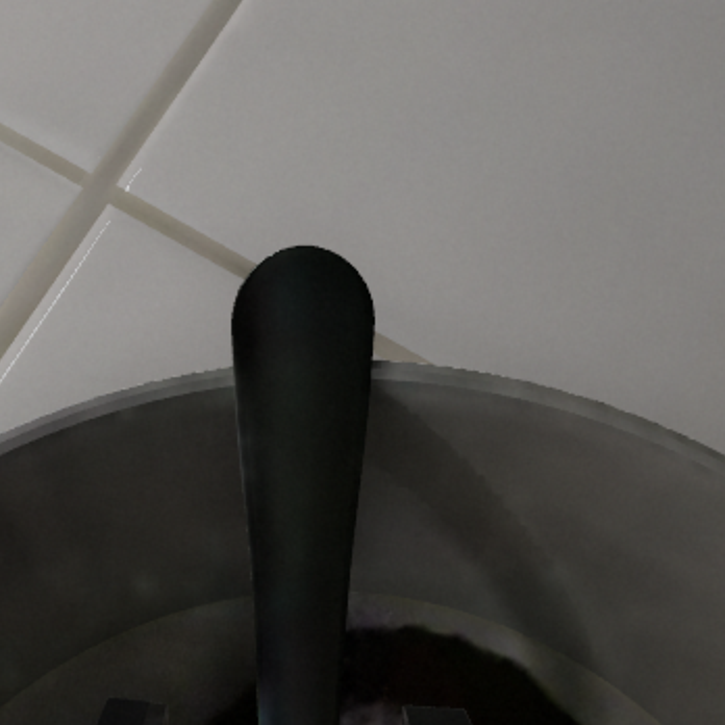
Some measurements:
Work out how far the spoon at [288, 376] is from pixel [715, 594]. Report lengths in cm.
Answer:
about 5 cm
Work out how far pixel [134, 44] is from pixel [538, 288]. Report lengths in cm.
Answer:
about 7 cm
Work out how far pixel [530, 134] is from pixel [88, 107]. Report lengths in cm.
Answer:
about 7 cm
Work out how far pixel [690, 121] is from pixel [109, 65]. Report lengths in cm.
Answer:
about 9 cm
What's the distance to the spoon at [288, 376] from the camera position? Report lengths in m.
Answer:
about 0.13 m
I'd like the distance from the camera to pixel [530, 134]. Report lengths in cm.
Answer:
about 22 cm
